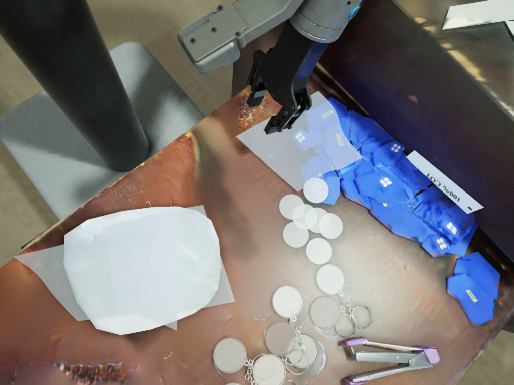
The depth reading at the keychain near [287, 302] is 0.514 m.
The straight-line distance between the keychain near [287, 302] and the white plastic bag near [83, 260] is 0.267 m.
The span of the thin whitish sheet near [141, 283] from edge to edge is 0.084 m.
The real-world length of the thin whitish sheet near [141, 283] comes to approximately 0.126 m.
